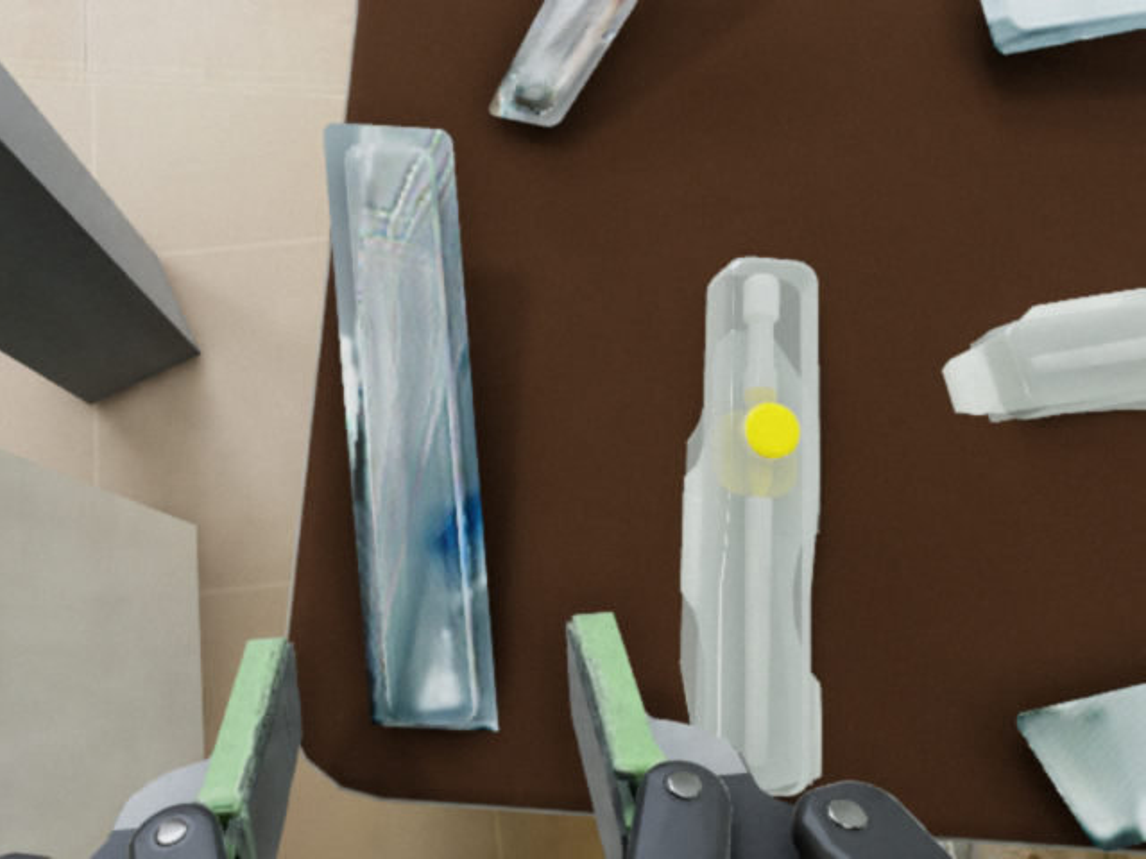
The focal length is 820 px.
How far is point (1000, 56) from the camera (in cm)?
21.7
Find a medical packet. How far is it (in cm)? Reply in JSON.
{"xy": [428, 441], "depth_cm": 16.6}
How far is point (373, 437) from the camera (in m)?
0.17
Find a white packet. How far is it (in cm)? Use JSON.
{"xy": [772, 720], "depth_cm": 17.0}
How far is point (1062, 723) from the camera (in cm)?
15.9
